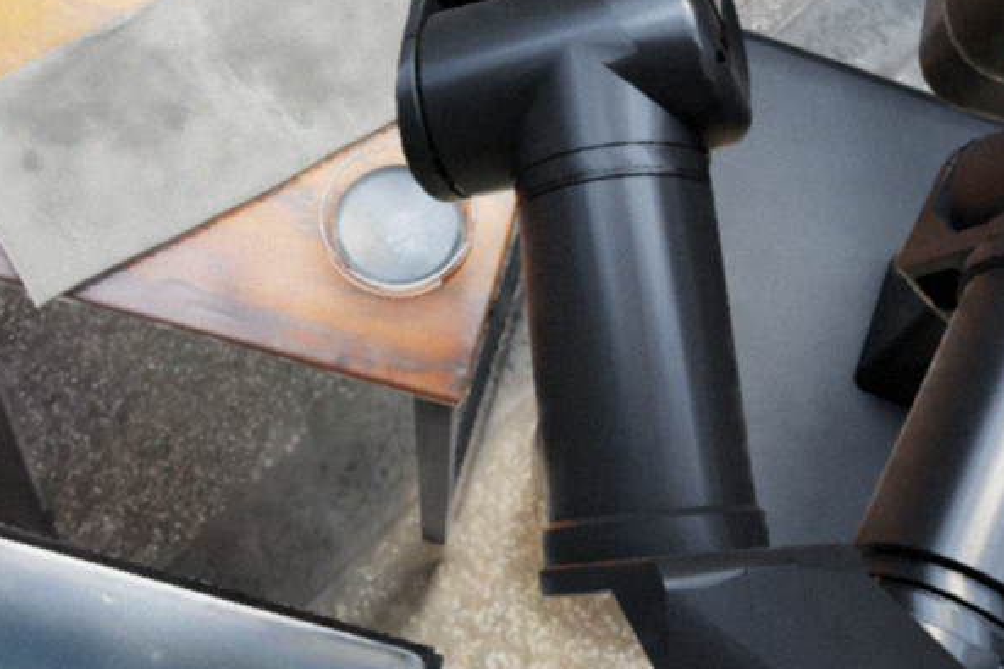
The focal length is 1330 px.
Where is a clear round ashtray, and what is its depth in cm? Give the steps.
Location: (368, 246)
Edges: (330, 178), (456, 272)
Span in pixels = √((456 - 330)² + (272 - 178)²) = 157 px
True span ≈ 11.2 cm
Depth = focal length · true span / span in pixels = 1330 · 11.2 / 157 = 94.9 cm
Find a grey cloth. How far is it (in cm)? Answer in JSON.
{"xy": [127, 109], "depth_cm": 97.6}
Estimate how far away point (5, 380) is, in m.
1.65
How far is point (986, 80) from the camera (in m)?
0.79
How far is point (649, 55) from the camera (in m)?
0.48
